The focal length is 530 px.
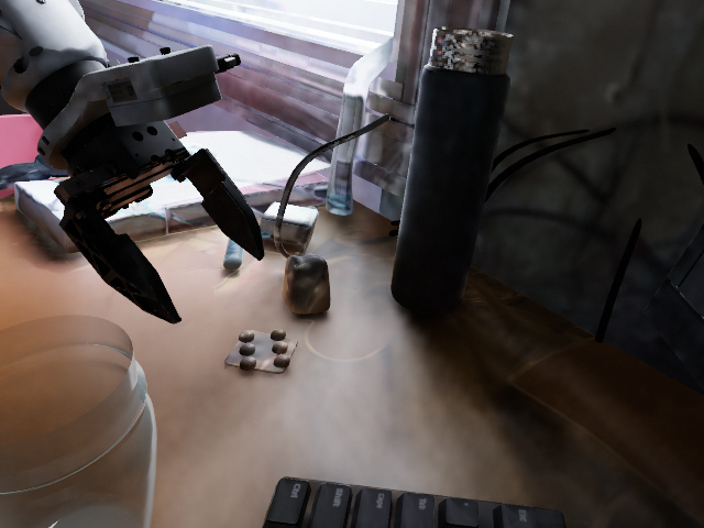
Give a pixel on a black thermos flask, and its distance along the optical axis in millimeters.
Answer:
[424,249], 399 millimeters

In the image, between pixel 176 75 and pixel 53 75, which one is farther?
pixel 53 75

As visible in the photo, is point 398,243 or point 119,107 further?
point 398,243

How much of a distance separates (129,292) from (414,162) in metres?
0.213

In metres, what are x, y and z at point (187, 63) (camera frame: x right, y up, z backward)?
(-0.076, 0.093, -0.247)

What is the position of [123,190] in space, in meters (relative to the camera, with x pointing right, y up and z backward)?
(-0.130, 0.042, -0.303)

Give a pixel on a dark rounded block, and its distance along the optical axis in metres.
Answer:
(307, 295), 0.408 metres

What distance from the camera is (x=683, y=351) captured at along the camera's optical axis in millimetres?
212

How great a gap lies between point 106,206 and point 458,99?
0.223m

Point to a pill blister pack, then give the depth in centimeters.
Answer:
(276, 353), 36.4 centimeters

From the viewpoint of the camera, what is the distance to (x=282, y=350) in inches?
14.31

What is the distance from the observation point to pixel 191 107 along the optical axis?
254mm

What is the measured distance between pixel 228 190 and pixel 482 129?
17.2 cm

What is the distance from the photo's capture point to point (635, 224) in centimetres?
38.3

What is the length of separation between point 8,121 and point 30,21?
29.15 inches

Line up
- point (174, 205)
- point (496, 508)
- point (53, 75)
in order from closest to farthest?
point (496, 508) < point (53, 75) < point (174, 205)

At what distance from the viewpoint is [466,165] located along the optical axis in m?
0.366

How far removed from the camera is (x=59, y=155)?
288mm

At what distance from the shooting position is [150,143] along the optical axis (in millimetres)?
285

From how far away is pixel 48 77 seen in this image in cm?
27.6
